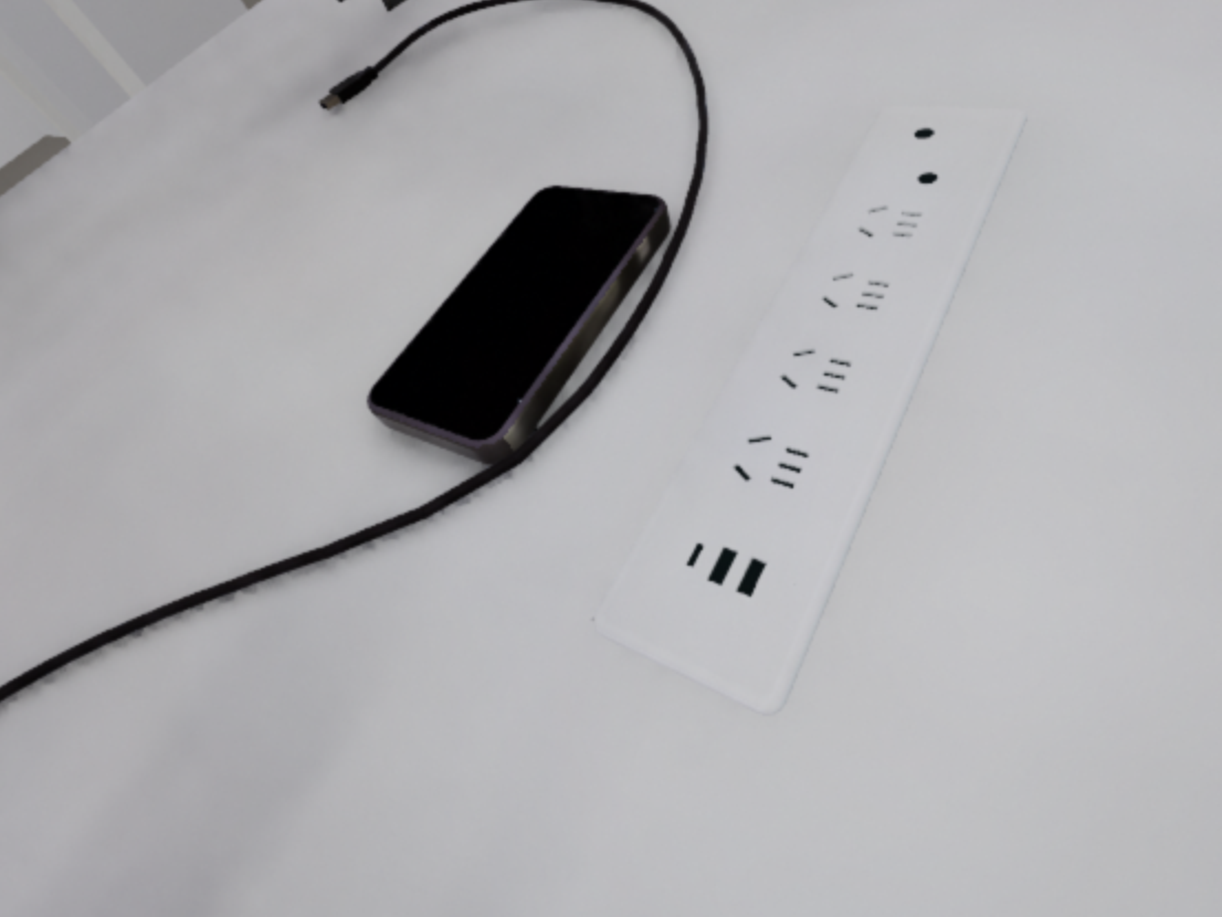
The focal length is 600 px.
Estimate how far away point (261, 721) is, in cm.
20.7
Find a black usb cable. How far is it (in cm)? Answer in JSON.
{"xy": [25, 681], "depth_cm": 23.7}
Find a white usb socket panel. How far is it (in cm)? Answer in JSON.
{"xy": [743, 624], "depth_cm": 17.9}
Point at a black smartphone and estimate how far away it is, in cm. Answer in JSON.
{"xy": [513, 306], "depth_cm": 26.5}
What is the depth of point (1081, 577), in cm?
16.6
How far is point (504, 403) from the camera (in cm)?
23.5
